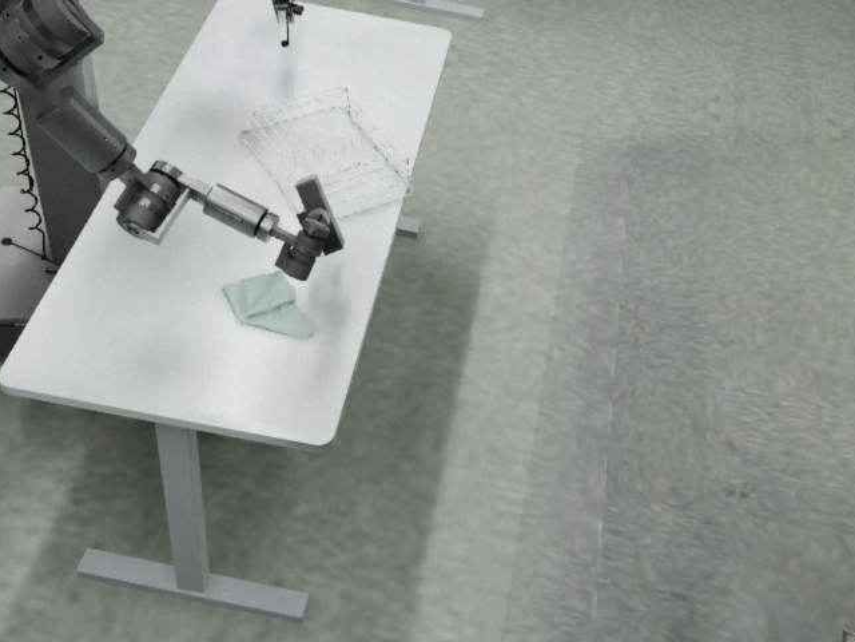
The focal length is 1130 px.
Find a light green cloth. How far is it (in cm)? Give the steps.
Position in the image: (253, 294)
Edge pixels: (245, 323), (296, 292)
Apparent size = √((296 - 245)² + (323 - 292)²) = 60 px
True size ≈ 13.9 cm
Depth = focal length · true size / apparent size = 1130 · 13.9 / 60 = 261.8 cm
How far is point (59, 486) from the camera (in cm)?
302.9
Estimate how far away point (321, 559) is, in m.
2.974
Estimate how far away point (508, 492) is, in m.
3.194
